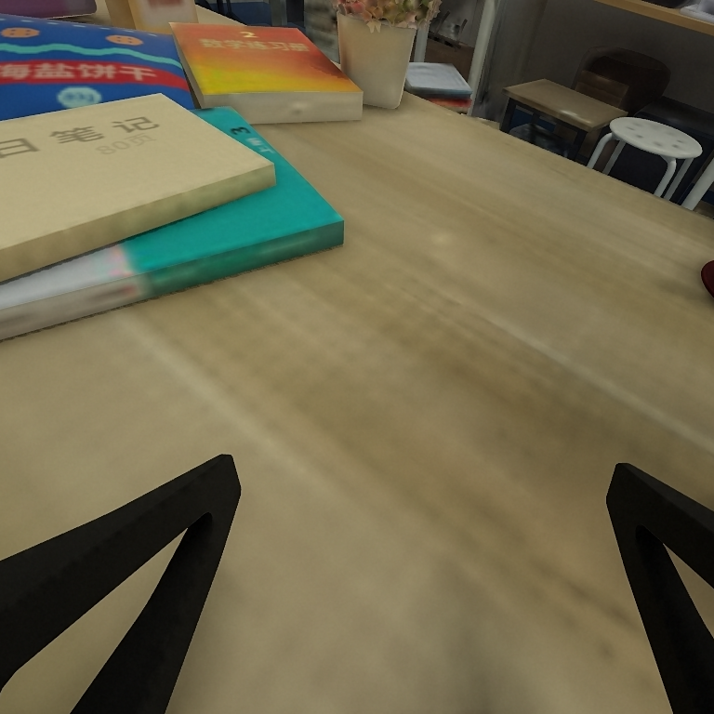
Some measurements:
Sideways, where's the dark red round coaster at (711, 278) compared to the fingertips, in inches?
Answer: 9 inches right.
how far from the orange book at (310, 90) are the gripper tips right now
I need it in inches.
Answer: 17 inches.
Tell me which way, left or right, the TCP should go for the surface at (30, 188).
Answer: Left.
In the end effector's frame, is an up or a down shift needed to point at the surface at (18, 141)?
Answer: Up.
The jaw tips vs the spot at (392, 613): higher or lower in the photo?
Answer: Higher.
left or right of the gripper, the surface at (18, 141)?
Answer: Left.
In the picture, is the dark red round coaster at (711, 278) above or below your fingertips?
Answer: Above.
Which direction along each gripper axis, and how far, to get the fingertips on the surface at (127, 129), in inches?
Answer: 8 inches left, 3 inches up, 9 inches forward.
